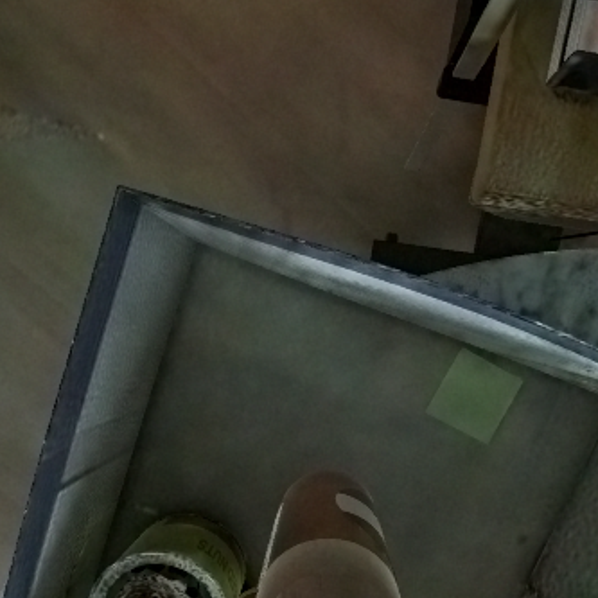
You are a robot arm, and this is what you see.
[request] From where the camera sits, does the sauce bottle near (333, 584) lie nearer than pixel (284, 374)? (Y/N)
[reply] Y.
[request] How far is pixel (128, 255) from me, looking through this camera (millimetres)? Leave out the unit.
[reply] 230
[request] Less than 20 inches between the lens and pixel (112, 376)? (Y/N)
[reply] Y.
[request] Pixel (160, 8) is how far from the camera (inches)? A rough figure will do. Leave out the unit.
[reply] 45
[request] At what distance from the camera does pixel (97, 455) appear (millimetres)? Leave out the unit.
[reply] 255
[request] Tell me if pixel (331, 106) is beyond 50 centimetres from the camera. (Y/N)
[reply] Y.
